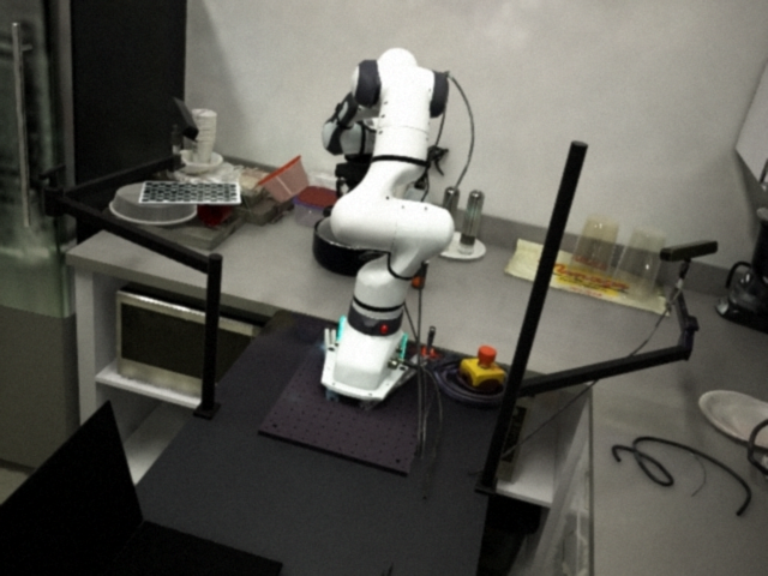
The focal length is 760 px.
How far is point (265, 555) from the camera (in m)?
1.23
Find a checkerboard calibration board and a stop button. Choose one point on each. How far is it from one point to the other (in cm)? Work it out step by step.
Checkerboard calibration board: at (165, 192), depth ≈ 236.6 cm
Stop button: at (478, 372), depth ≈ 171.0 cm
Gap in the image plane ≈ 101.8 cm
Depth gap = 236.6 − 171.0 = 65.6 cm
Total distance = √(gap in the image plane² + depth gap²) = √(101.8² + 65.6²) = 121.1 cm
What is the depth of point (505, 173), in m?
2.55
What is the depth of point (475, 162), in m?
2.56
